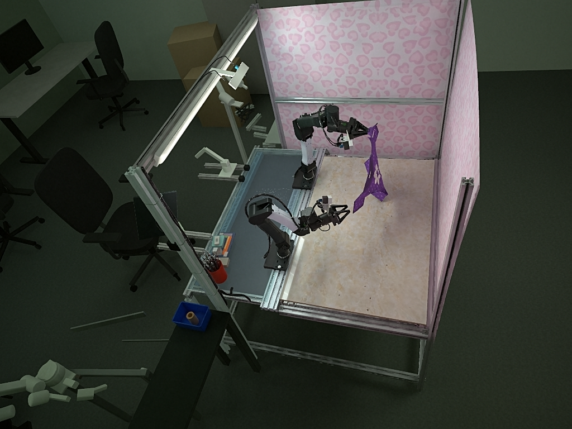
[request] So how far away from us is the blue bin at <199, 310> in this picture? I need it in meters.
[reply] 2.02
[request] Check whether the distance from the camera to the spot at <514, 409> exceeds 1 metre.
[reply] yes
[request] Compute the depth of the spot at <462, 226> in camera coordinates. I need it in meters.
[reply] 1.15
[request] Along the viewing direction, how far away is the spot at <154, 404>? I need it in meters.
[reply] 1.76
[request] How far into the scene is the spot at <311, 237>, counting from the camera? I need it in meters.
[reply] 2.21
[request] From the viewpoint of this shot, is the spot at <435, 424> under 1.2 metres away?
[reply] no
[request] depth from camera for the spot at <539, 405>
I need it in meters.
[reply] 2.13
